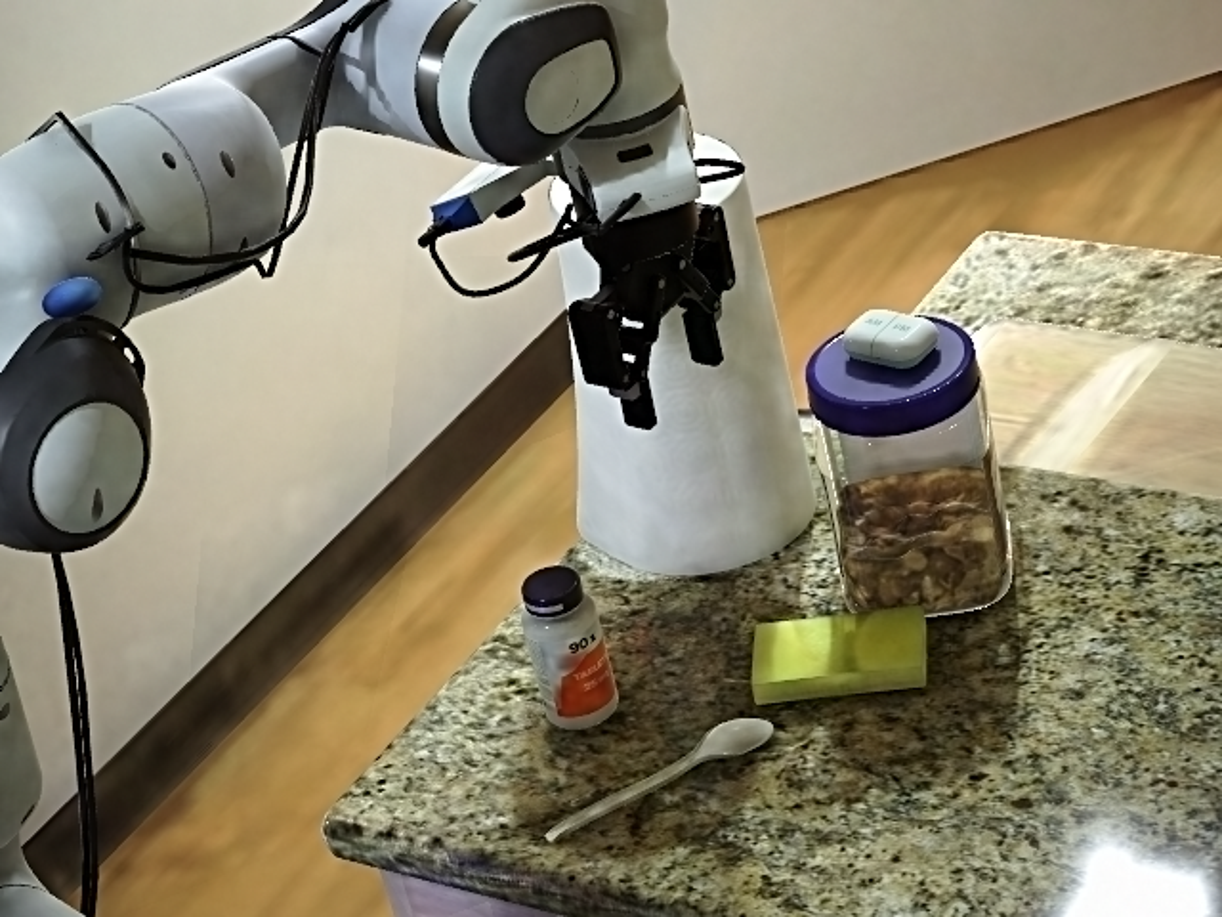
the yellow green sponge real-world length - 11 cm
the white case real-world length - 6 cm
